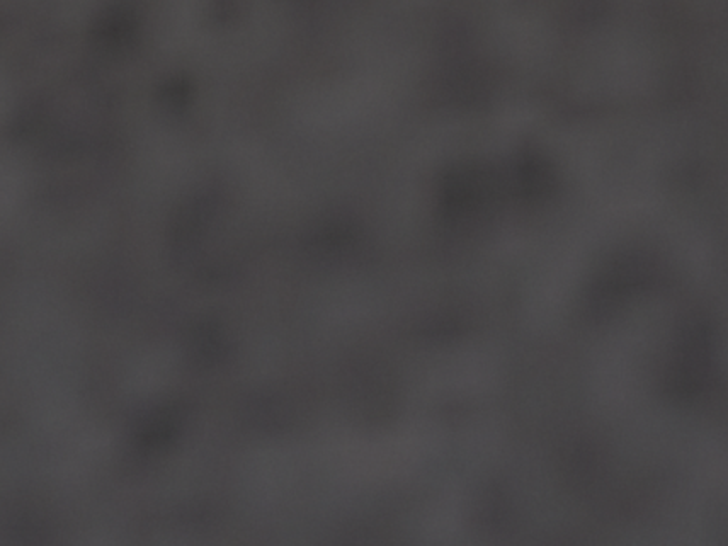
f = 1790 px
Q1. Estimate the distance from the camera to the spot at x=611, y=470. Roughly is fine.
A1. The depth is 23 centimetres.

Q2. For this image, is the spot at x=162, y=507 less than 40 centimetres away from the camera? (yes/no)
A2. yes

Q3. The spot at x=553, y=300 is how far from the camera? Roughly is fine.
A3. About 25 centimetres.

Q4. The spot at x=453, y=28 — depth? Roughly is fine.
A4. Somewhere near 27 centimetres.

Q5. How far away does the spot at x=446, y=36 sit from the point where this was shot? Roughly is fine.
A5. It's 27 centimetres away.

